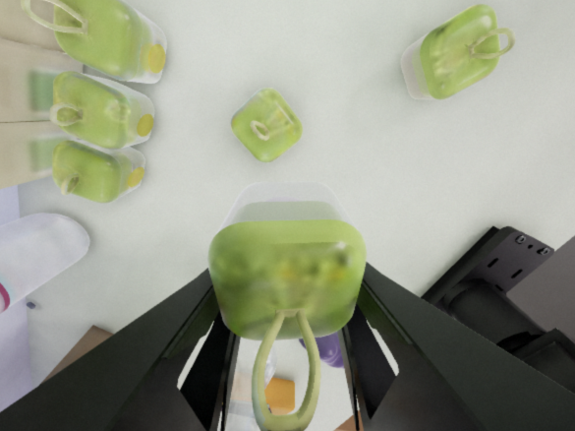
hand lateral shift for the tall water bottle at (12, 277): left: 22.5 centimetres
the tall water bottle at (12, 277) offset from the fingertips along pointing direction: 4.7 centimetres
